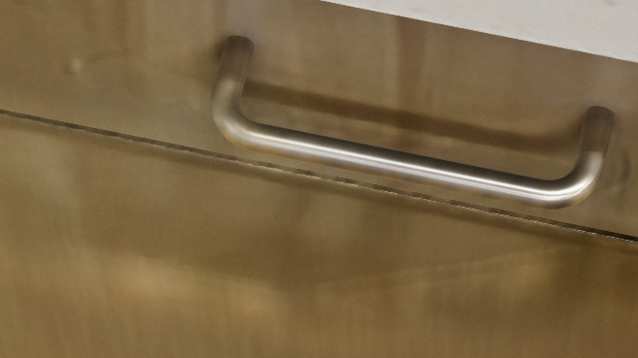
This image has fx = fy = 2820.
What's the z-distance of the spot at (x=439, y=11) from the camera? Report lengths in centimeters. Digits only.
67.0

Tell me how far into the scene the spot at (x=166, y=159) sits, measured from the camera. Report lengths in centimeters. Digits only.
84.5

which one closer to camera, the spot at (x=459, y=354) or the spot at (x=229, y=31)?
spot at (x=229, y=31)

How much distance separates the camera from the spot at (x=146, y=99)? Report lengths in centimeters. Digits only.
81.3

